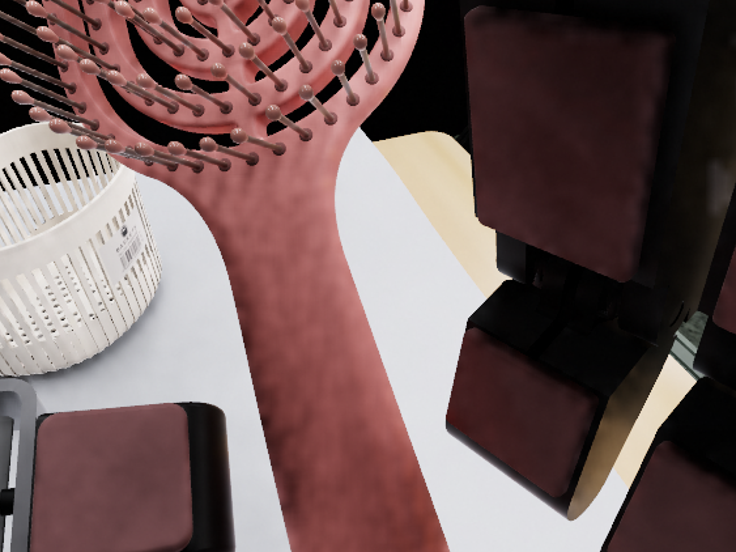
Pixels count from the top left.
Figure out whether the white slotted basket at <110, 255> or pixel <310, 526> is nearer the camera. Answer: pixel <310, 526>
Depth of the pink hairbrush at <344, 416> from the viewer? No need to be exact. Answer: approx. 9 cm
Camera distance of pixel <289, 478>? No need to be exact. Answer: approx. 9 cm
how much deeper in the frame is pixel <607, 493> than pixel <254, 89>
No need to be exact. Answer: approx. 20 cm
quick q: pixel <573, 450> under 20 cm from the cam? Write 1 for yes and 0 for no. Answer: 1
